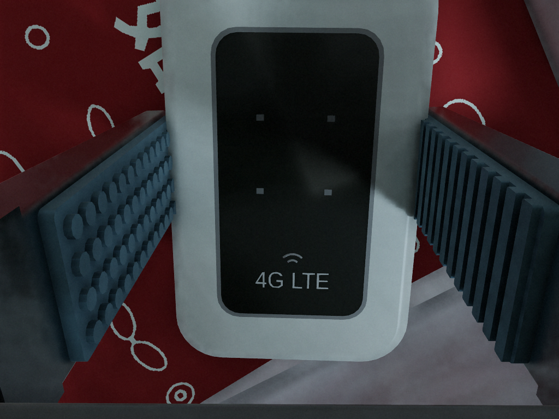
Checking: how far is pixel <58, 130> from my camera right now? Round it. Answer: about 14 cm
Pick the farther one: pixel <224, 14> or pixel <152, 26>. Answer: pixel <152, 26>
depth of pixel <92, 388>
Round it. Answer: about 16 cm
Looking at this photo, what's the depth of pixel <497, 40>? Round it. Answer: about 14 cm
Is the camera more than 4.6 cm away from pixel <309, 324>? Answer: yes
Along the viewing direction, how far away is pixel <176, 4>? Round it. Answer: about 9 cm
